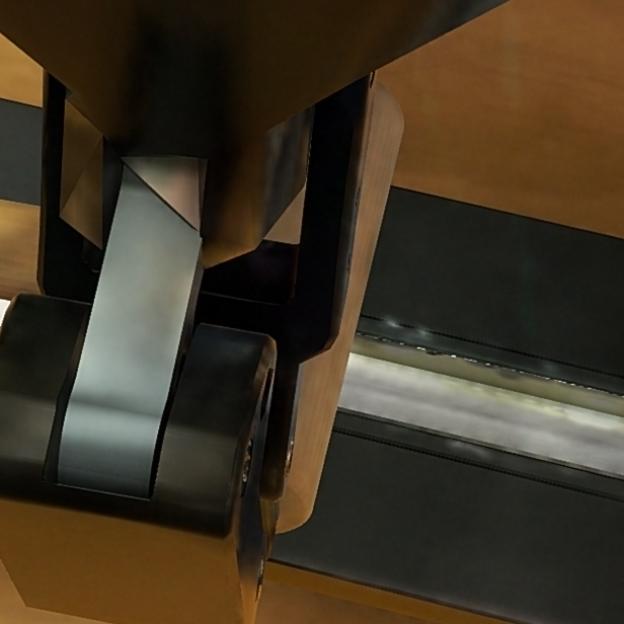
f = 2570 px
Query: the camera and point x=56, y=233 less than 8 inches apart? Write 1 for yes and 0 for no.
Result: 0
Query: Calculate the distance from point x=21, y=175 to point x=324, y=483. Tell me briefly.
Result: It's about 2.9 inches.
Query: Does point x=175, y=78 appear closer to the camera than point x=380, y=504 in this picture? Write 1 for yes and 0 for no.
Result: 1
